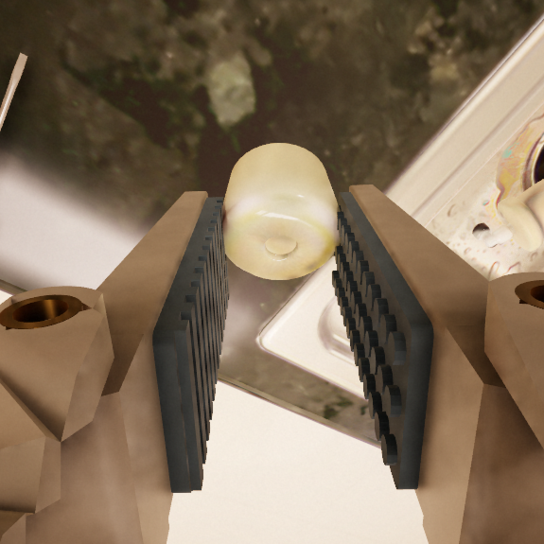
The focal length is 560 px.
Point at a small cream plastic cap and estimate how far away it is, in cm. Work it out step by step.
Position in the image: (265, 240)
Opposite edges: (278, 142), (283, 279)
Apparent size = √((283 − 278)² + (279 − 142)²) = 137 px
Actual size ≈ 2.4 cm
Distance = focal length × actual size / apparent size = 560 × 2.4 / 137 = 9.8 cm
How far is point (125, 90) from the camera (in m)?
0.24
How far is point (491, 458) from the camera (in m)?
0.04
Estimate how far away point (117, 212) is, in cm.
27.3
